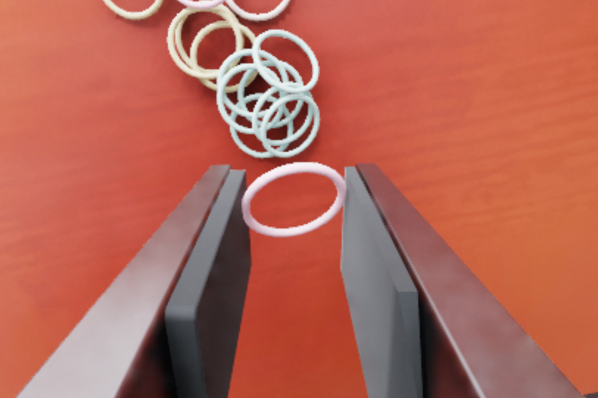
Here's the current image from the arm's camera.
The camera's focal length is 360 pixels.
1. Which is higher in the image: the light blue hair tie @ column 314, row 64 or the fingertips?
the light blue hair tie @ column 314, row 64
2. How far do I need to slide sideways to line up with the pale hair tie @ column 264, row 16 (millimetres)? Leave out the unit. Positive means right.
-8
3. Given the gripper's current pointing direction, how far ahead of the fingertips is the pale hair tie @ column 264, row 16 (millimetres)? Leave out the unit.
45
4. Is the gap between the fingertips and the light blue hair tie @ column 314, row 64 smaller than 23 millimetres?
no
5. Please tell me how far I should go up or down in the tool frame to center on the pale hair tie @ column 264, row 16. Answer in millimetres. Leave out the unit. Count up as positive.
42
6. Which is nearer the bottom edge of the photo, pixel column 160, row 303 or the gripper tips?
pixel column 160, row 303
